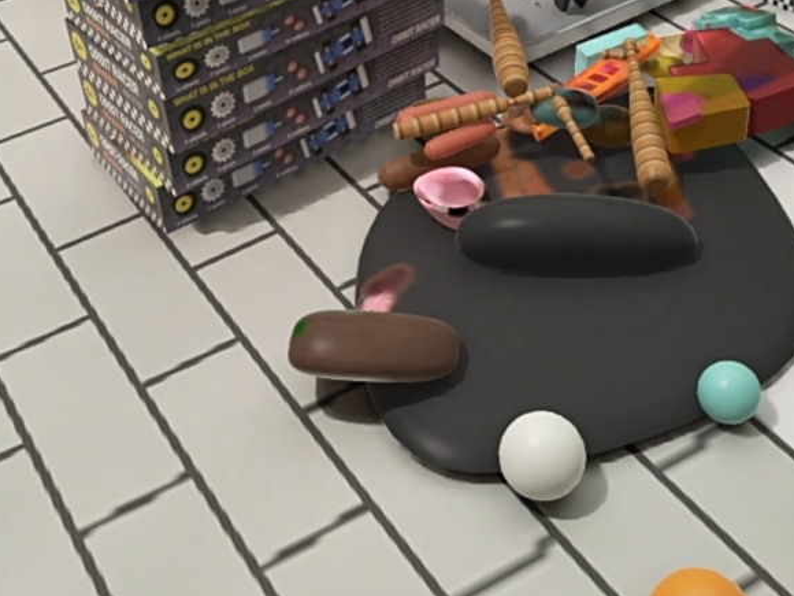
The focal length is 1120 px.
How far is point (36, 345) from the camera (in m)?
0.702
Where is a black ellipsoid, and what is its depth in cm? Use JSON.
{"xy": [603, 229], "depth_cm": 68.9}
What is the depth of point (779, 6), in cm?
98.9
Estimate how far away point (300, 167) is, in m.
0.832
